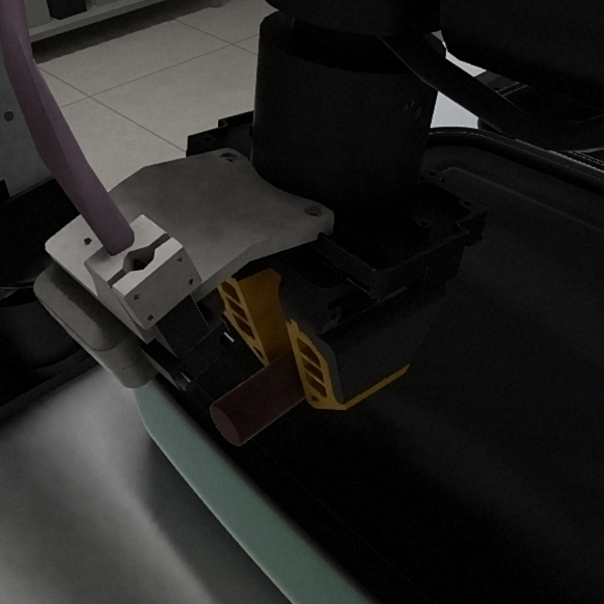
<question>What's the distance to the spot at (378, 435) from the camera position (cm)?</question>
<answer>about 36.2 cm</answer>
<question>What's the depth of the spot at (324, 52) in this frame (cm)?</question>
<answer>about 22.9 cm</answer>
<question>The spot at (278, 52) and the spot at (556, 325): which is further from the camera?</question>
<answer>the spot at (556, 325)</answer>
